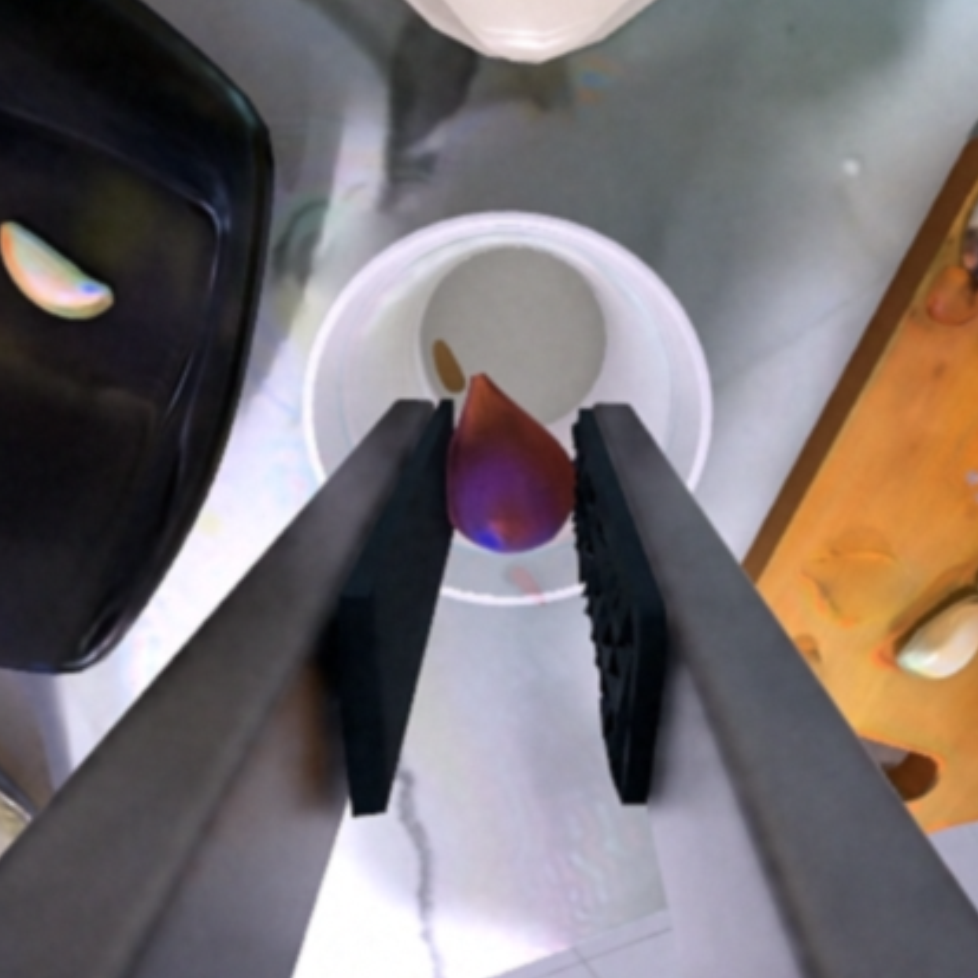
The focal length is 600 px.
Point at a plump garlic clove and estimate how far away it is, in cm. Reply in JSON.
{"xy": [957, 629], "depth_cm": 18.9}
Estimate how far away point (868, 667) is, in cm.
20.4
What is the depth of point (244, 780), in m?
0.030
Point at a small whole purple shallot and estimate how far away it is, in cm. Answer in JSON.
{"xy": [504, 499], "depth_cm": 8.2}
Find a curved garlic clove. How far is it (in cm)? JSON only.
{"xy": [38, 277], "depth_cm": 15.8}
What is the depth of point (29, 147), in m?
0.156
